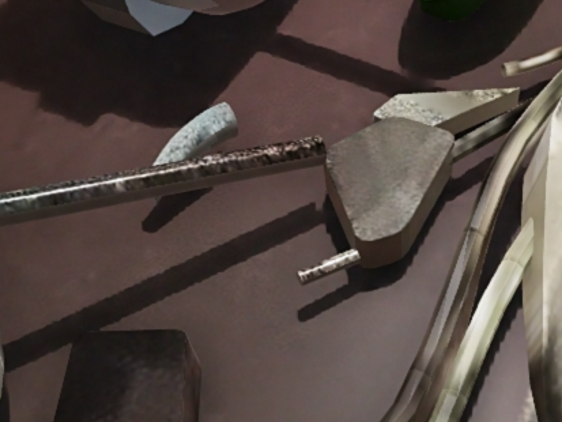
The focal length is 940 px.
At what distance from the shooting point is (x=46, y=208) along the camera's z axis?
216 mm

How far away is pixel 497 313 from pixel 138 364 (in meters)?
0.081

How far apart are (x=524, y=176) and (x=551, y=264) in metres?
0.044

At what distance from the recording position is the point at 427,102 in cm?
25.4

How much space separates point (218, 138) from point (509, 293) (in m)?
0.088

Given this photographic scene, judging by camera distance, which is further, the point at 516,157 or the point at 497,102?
the point at 497,102

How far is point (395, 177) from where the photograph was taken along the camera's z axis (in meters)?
0.233

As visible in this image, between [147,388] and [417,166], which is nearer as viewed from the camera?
[147,388]

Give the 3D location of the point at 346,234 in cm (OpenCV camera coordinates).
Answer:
(1.7, 0.6, 24.0)

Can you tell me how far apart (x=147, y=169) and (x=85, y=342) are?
0.140 feet

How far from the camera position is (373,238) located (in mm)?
224

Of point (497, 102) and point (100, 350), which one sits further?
point (497, 102)

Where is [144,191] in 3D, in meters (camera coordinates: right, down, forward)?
(-0.032, -0.005, 0.223)

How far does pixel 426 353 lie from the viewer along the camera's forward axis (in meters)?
0.193

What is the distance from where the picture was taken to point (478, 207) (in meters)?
0.212

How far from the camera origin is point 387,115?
9.96 inches

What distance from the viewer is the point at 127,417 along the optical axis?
0.205 metres
